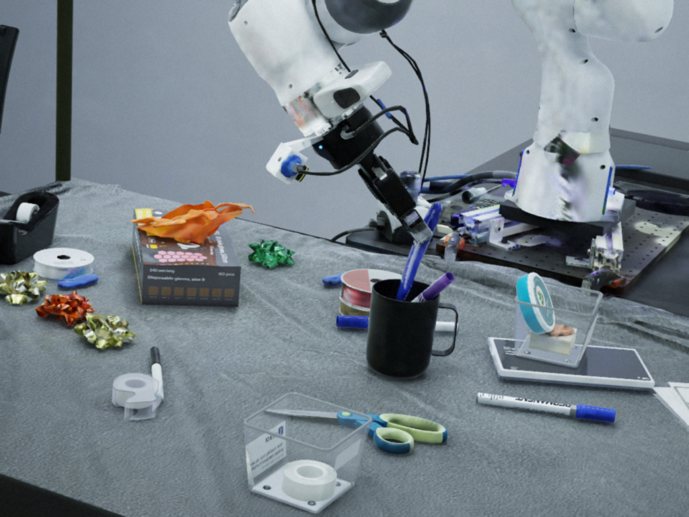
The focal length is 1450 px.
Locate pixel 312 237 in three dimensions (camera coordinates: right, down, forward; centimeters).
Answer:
(-5.0, -3.3, 227.3)

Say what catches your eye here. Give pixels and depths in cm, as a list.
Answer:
- blue marker (528,406): 170.2 cm
- clear container (281,435): 139.7 cm
- black mug (403,335): 173.1 cm

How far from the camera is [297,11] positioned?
166.8 cm

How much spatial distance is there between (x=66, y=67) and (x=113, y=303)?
1.958 ft

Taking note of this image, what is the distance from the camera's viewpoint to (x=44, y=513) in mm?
1424

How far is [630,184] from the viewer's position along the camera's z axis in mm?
2443

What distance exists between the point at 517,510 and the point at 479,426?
0.647 feet

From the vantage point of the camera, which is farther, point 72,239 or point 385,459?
point 72,239

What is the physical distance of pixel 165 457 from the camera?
59.14 inches

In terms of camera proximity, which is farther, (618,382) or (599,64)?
(599,64)

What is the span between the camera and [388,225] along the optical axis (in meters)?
2.289

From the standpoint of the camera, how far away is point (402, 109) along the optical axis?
1.644 meters

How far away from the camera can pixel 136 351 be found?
5.781ft

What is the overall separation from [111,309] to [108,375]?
0.216 meters

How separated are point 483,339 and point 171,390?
0.463 m

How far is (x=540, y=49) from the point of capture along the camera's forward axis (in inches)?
87.33

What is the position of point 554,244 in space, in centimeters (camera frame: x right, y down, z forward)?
(33.7, -2.3, 231.6)
